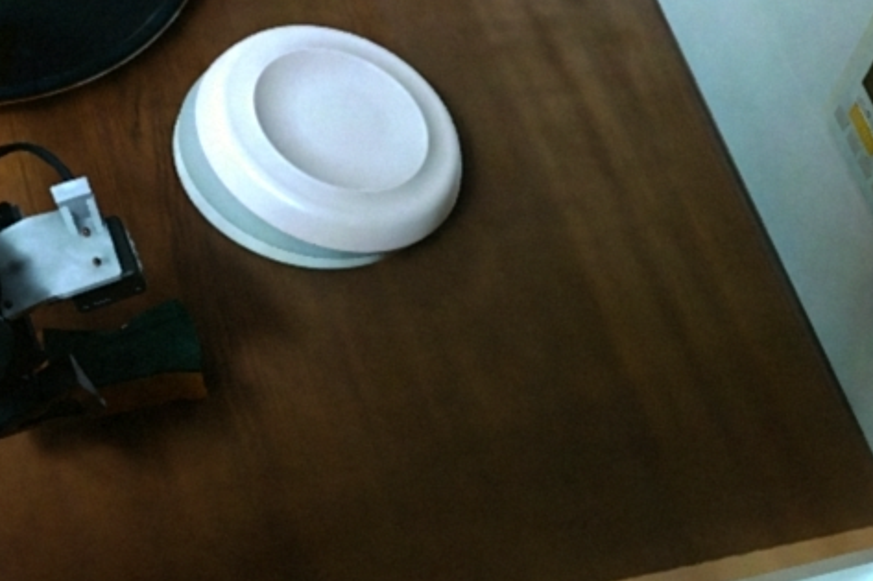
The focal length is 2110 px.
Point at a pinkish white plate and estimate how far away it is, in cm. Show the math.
Position in the image: (333, 154)
Edge pixels: (205, 76), (455, 201)
Size in the image = sqrt((455 - 205)^2 + (201 - 76)^2) = 280 px
True size ≈ 18.2 cm
Depth = focal length * true size / size in the image = 2110 * 18.2 / 280 = 137.2 cm
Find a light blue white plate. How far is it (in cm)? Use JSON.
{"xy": [242, 220], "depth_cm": 135.6}
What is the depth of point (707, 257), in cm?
147.4
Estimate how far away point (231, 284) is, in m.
1.35
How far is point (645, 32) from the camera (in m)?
1.57
